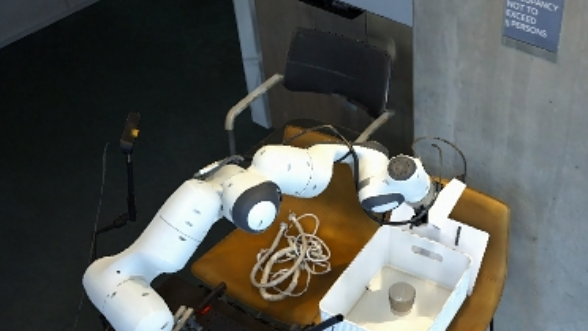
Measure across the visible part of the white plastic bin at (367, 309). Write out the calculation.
Real span ≈ 31.9 cm
Edges: (347, 267), (445, 330)
Span in the image = sqrt((445 - 347)^2 + (330 - 267)^2) = 117 px
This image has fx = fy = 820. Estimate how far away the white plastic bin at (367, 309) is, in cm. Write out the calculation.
Depth = focal length * real span / span in the image = 820 * 31.9 / 117 = 223.6 cm
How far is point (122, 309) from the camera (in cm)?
166.7
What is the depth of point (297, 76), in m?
3.361
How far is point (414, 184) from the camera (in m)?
1.991
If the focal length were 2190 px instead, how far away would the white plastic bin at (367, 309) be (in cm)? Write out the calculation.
Depth = focal length * real span / span in the image = 2190 * 31.9 / 117 = 597.1 cm
